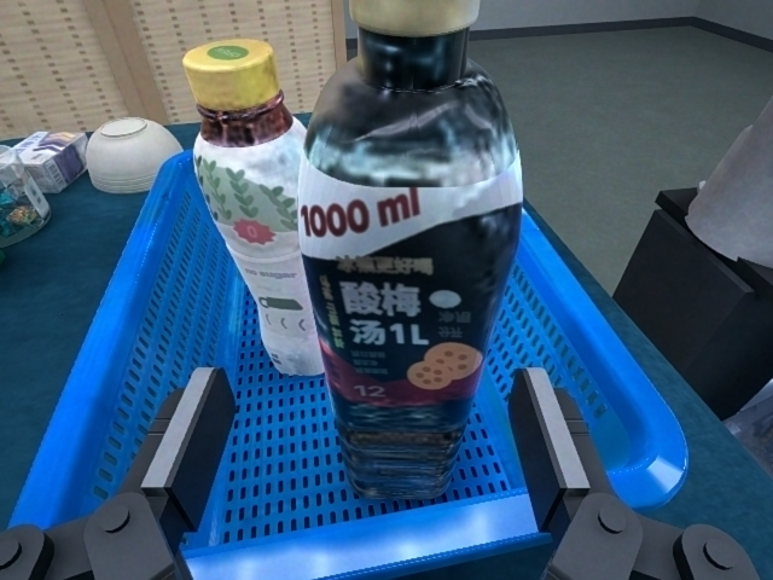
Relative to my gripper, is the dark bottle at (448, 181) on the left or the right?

right

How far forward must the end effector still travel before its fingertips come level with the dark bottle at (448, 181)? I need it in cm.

0.7 cm

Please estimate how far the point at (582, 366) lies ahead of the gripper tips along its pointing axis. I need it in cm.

6.3 cm

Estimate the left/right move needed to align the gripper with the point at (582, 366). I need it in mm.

right 107 mm

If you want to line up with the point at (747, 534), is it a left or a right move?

right

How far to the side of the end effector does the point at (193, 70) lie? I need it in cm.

left 7.6 cm

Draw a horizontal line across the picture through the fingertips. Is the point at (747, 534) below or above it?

below

